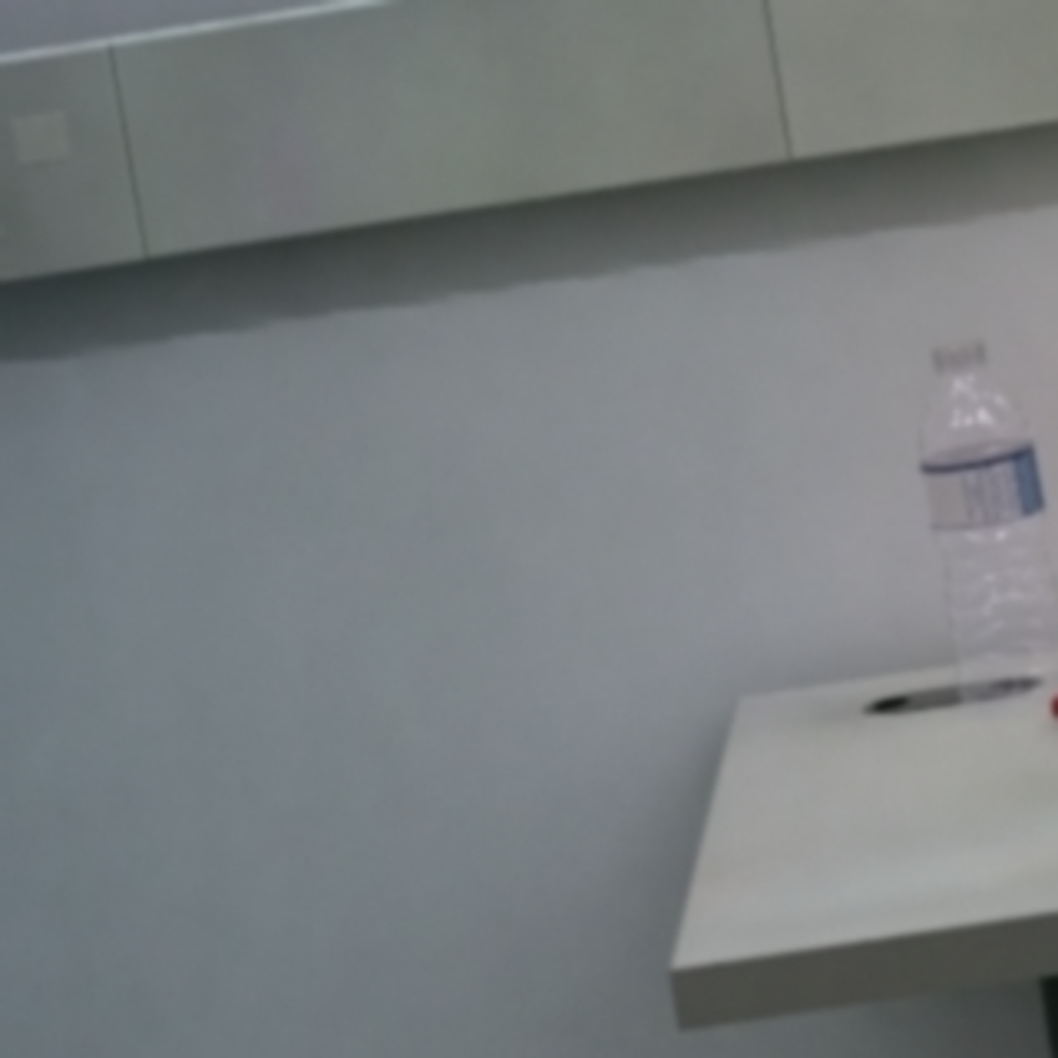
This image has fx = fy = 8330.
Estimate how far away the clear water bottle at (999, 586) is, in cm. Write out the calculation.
True size ≈ 18.9 cm
Edges: (961, 370), (1022, 716)
Size in the image = √((1022 - 961)² + (716 - 370)²) = 351 px
Depth = focal length × true size / size in the image = 8330 × 18.9 / 351 = 448.5 cm
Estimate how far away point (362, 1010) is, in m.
4.74
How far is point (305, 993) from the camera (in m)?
4.74
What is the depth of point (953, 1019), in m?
4.75
